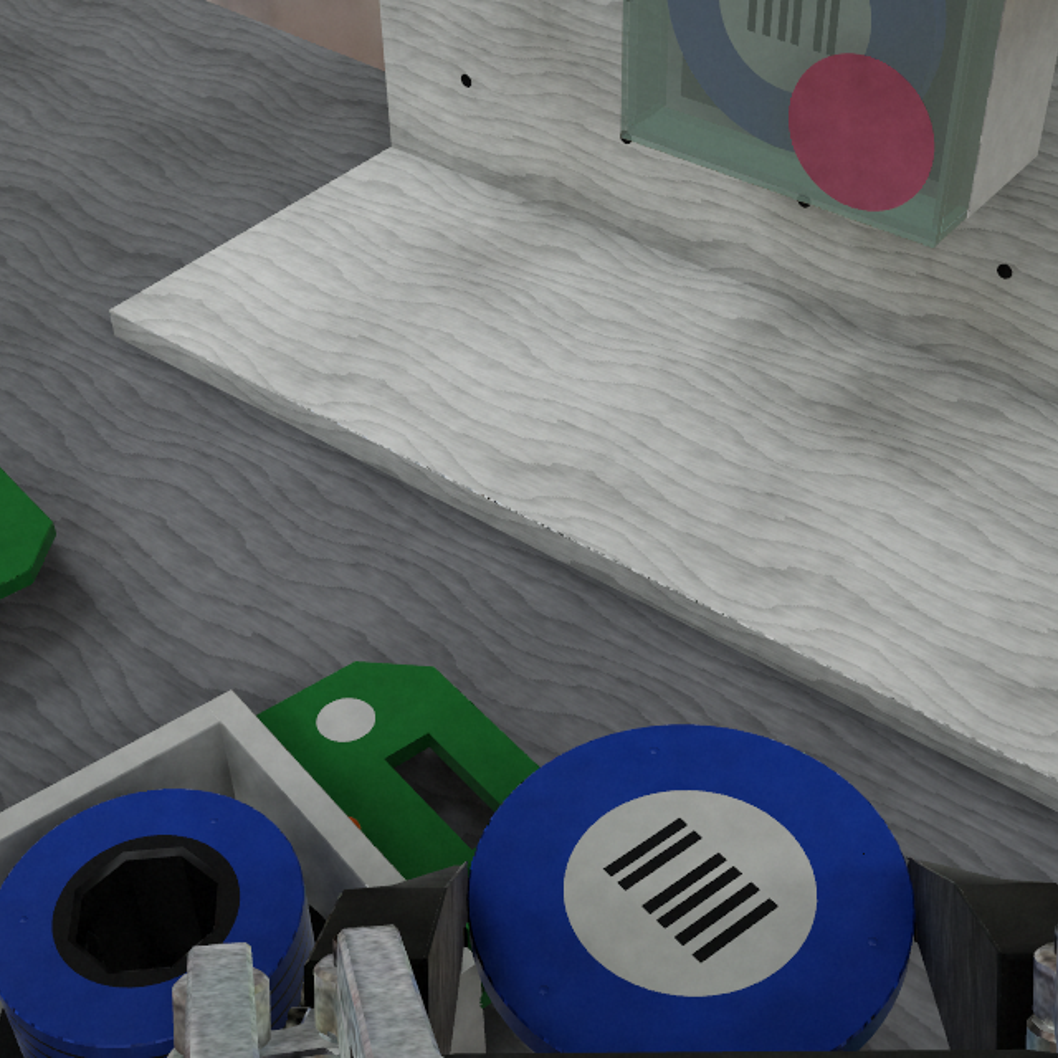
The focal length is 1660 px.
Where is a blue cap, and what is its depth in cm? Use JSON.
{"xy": [622, 934], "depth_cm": 21.8}
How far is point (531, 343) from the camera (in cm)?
43.1
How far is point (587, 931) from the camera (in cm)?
21.9
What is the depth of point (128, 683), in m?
0.35
